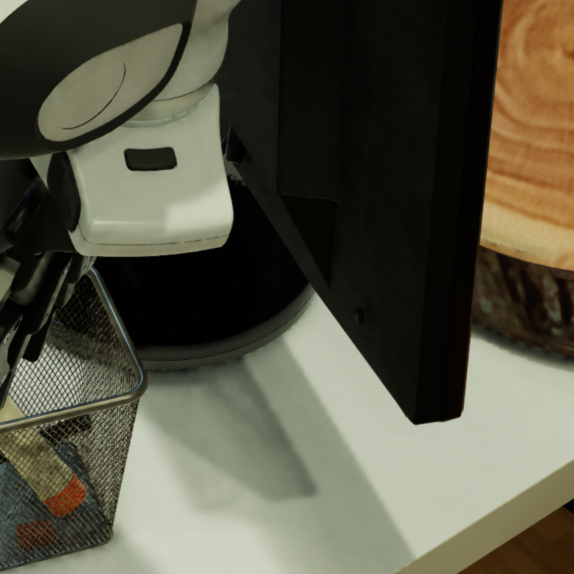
Estimate the real-world distance between point (443, 394) and point (32, 233).
A: 20.2 centimetres
B: 10.2 centimetres
A
the camera and point (88, 156) less than 200 centimetres apart?
A: Yes
B: No
A
What distance is point (161, 12) from the camera at?
A: 93.8 centimetres
B: 59.1 centimetres
A
I'm trying to figure out if point (241, 287) or point (80, 267) is closer to the camera. Which?
A: point (241, 287)
B: point (80, 267)
B
quick q: point (32, 233) under 200 centimetres from the cam?
A: No
B: Yes
B
